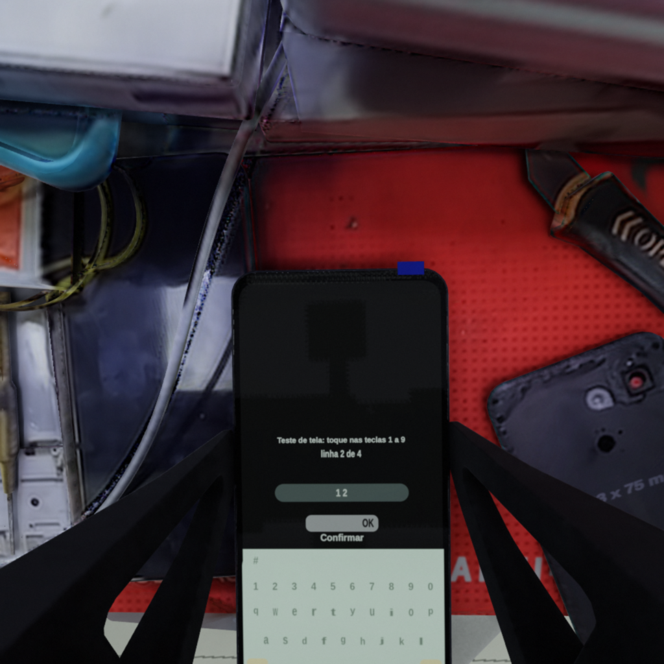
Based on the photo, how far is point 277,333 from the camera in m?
0.109

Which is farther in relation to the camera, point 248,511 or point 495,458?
point 248,511

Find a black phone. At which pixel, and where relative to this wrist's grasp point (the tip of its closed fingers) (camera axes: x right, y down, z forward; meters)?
[351, 528], offset (0.004, 0.030, -0.004)

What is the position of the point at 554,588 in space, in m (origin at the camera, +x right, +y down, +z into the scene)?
(0.091, 0.105, 0.130)

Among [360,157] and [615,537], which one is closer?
[615,537]

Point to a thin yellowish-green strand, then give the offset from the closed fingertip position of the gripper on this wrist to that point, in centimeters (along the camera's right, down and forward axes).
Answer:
[98,246], offset (-9.1, -7.0, 0.7)

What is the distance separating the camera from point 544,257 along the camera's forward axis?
0.125 m

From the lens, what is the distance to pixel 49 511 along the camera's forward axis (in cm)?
12.7

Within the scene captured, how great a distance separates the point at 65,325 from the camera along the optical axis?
12.5cm

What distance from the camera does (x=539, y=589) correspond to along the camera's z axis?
0.260 feet

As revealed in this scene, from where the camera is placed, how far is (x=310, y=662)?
110 mm

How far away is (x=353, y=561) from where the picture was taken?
109mm

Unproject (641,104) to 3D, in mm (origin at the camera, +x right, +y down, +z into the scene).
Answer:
(85, -62, 86)

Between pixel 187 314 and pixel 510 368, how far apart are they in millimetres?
122

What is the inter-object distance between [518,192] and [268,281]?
0.340 feet

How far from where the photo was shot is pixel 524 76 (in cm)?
8.1

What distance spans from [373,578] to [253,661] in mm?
51

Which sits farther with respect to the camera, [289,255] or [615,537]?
[289,255]

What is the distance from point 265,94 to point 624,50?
0.268ft
